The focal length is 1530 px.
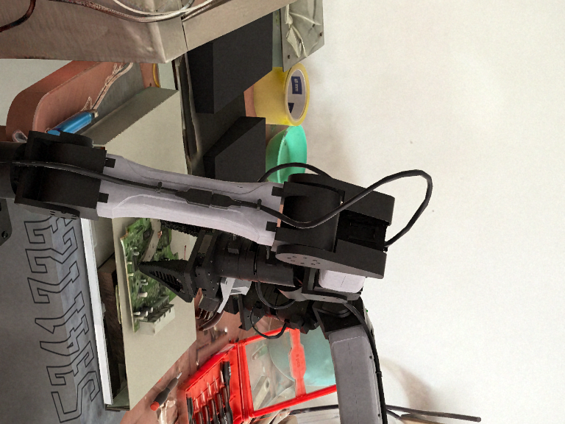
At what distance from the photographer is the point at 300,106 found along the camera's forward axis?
8.126 feet

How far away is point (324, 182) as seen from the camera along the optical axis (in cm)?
165.3

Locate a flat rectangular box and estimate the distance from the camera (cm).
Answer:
(95, 243), 196.3 cm

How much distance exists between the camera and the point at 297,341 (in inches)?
96.34

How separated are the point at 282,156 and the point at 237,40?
366 millimetres

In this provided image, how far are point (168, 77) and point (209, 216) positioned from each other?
1.736 feet

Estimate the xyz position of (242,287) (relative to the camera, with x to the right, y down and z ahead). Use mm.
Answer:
(-53, 100, 2022)

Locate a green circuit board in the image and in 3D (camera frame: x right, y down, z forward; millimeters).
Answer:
(155,297), at (-168, 114, 2029)

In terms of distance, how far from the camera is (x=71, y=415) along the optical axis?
1966 millimetres

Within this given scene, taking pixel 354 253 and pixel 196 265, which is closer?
pixel 354 253

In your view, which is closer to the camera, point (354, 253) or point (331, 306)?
point (354, 253)

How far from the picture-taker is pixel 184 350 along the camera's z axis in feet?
7.093

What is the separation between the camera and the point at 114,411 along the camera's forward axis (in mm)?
2059

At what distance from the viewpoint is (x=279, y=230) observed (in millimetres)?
1639

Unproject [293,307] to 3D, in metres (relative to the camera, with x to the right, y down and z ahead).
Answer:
(0.015, 0.133, 2.132)

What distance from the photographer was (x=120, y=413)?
6.805 feet

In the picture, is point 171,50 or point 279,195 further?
point 171,50

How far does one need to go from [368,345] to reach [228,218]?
485 mm

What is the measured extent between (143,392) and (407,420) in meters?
0.866
